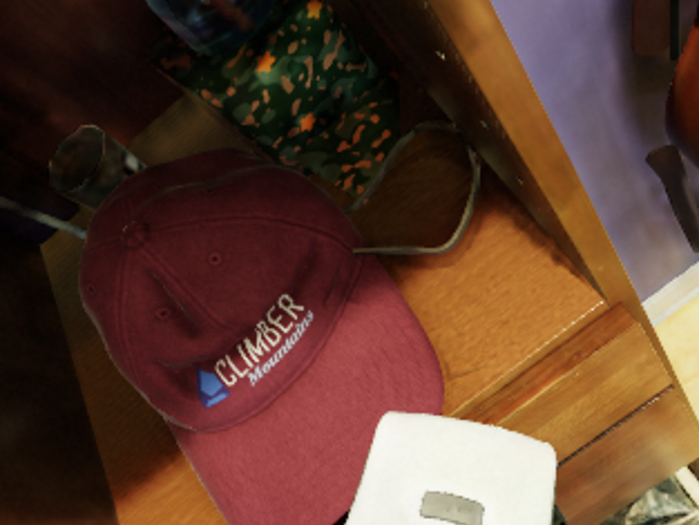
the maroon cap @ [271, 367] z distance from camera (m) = 0.43
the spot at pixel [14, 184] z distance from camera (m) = 0.61
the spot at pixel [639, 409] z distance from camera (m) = 0.50
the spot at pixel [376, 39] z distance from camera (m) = 0.57
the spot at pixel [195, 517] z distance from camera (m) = 0.48
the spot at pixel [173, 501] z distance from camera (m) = 0.49
